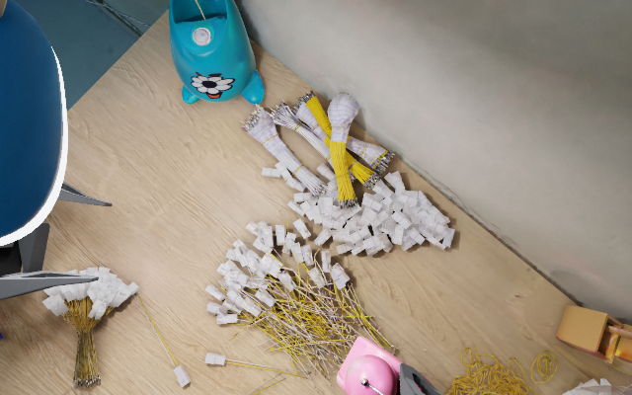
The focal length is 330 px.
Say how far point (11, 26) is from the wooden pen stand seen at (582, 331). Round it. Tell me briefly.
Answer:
64 centimetres
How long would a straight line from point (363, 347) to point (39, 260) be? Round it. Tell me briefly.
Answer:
My estimate is 36 centimetres.
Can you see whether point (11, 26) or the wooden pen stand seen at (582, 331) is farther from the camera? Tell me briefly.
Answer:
The wooden pen stand seen at (582, 331) sits farther back.
